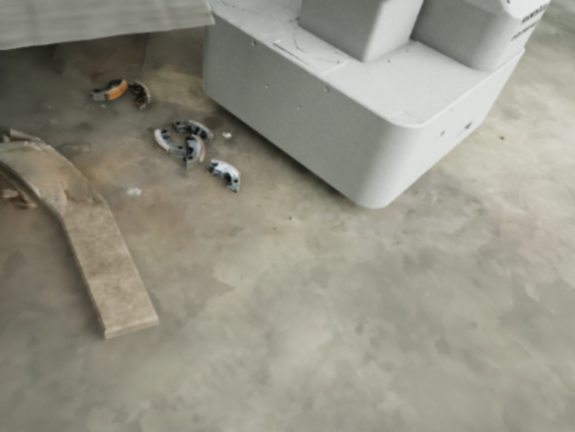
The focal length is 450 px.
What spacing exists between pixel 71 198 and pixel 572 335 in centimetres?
89.0

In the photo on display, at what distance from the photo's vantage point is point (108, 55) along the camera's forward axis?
1110 millimetres

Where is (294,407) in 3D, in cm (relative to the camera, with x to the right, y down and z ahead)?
(0.9, 26.4, 62.0)

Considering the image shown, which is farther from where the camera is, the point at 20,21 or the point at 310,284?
the point at 310,284

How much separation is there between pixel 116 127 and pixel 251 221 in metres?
0.369

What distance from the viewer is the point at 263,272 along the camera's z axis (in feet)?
2.487

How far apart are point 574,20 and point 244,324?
1875mm

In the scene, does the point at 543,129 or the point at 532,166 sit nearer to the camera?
the point at 532,166

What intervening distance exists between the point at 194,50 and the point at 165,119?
12.08 inches

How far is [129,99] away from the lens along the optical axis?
3.308ft

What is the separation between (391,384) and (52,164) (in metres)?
0.685

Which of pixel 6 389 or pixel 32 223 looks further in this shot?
pixel 32 223

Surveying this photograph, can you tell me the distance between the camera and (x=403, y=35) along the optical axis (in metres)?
0.852

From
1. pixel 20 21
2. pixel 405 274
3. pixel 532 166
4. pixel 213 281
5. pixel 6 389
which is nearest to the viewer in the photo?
pixel 20 21

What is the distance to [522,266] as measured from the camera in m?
0.865

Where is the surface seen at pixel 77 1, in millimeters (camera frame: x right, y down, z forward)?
(-145, -149, 310)

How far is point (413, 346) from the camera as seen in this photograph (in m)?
0.713

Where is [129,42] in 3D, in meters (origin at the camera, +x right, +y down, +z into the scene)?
(-0.410, -0.451, 1.164)

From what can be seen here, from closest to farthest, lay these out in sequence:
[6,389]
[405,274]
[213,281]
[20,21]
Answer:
[20,21], [6,389], [213,281], [405,274]

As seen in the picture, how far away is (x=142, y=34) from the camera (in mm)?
1200

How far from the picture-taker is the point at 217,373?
63.2 centimetres

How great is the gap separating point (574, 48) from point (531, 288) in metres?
1.196

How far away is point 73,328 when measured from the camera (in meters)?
0.640
